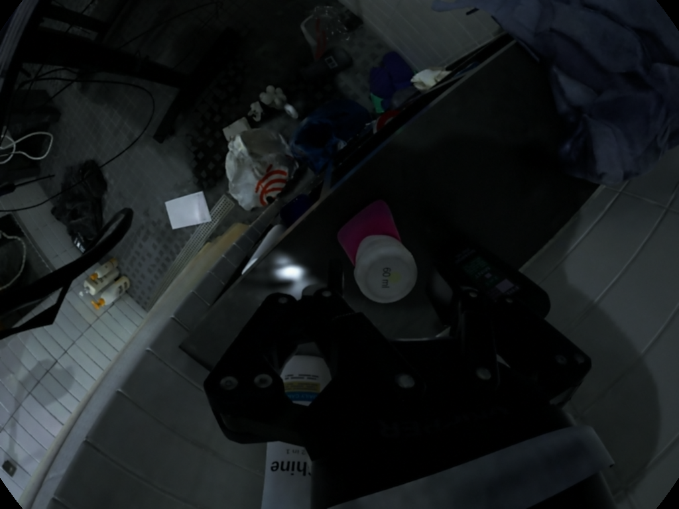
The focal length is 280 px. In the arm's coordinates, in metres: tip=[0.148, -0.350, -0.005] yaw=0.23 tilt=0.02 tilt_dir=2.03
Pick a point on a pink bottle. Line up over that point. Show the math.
Pink bottle: at (363, 236)
Spot straight below the gripper: (382, 267)
Error right in the image ≈ -0.010 m
Error up in the image ≈ 0.009 m
Image right, in the arm's axes = (cos(yaw), sin(yaw)) = (cos(0.23), sin(0.23)) = (0.974, 0.228)
Image up, in the arm's axes = (-sin(yaw), cos(yaw)) = (-0.228, 0.974)
Move = error right × image right + error up × image up = -0.010 × (0.974, 0.228) + 0.009 × (-0.228, 0.974) = (-0.012, 0.006) m
Goal = tip + move = (0.148, -0.350) + (-0.012, 0.006) = (0.136, -0.344) m
Length of the move = √((-0.012)² + 0.006²) = 0.013 m
Lined up already (within 0.02 m)? 0.013 < 0.02, so yes
